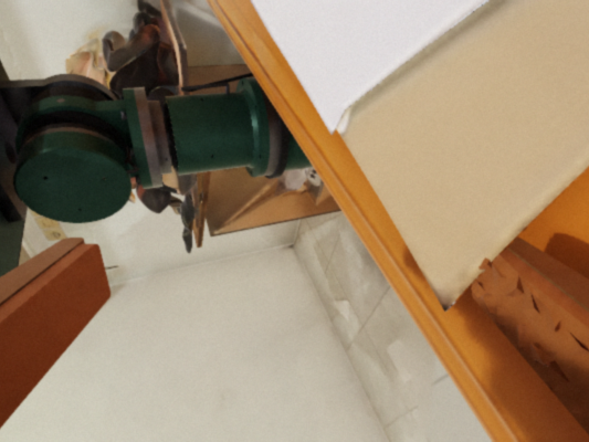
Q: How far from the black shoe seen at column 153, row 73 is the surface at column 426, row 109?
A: 107.4 cm.
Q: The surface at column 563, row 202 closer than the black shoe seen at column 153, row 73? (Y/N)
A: Y.
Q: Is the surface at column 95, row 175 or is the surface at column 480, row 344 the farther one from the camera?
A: The surface at column 95, row 175.
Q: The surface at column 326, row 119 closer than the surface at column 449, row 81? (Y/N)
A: N.
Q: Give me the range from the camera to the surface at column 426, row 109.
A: 7.3 cm.
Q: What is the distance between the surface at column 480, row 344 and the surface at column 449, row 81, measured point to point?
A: 8.0 cm.
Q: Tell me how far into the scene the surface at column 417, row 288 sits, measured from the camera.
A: 12.8 cm.
